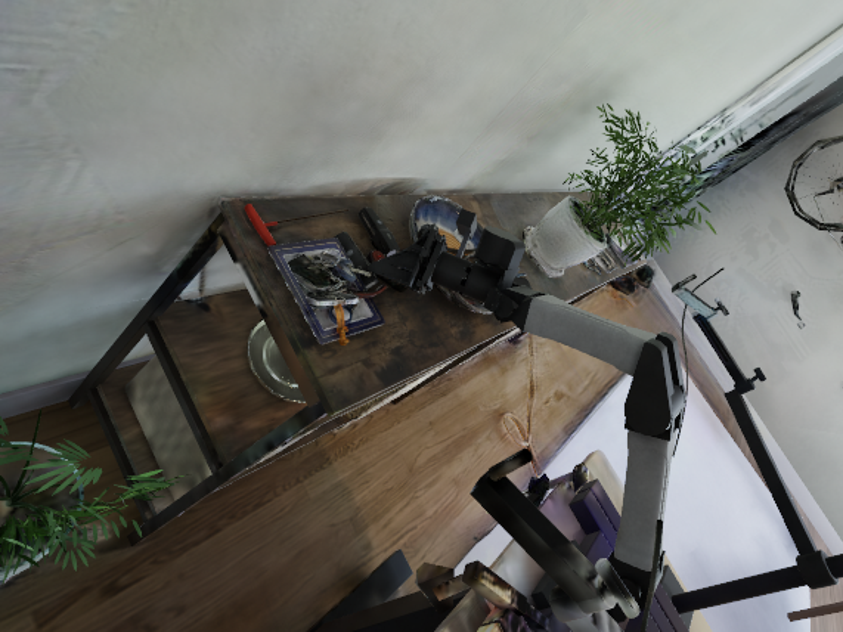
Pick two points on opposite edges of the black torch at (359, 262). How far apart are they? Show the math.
Physical size ≈ 10.4 cm
Edge pixels: (341, 232), (373, 284)
Apparent size = √((373 − 341)² + (284 − 232)²) = 61 px
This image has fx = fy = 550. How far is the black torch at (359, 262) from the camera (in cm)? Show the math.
Distance from the camera = focal length × physical size ÷ apparent size = 550 × 10.4 ÷ 61 = 93.8 cm
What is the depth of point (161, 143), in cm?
65.2
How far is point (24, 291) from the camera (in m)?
0.77
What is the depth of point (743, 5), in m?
1.29
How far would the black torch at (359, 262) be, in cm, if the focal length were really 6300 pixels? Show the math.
Distance from the camera = focal length × physical size ÷ apparent size = 6300 × 10.4 ÷ 61 = 1074.1 cm
